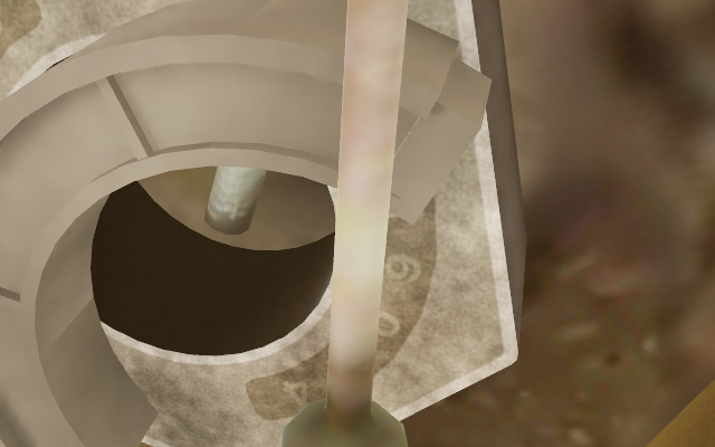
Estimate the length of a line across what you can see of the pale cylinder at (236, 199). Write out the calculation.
Real span ≈ 1.1 cm
Edge pixels: (211, 192), (255, 205)
Span in the image = √((255 − 211)² + (205 − 192)²) = 46 px
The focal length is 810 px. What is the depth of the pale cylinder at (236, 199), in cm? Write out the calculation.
Distance from the camera = focal length × real span / span in the image = 810 × 1.1 / 46 = 19.4 cm
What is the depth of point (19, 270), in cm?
14.8
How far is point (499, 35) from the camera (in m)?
0.167
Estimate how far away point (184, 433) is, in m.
0.190
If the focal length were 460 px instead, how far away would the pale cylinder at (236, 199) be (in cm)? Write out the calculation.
Distance from the camera = focal length × real span / span in the image = 460 × 1.1 / 46 = 11.0 cm
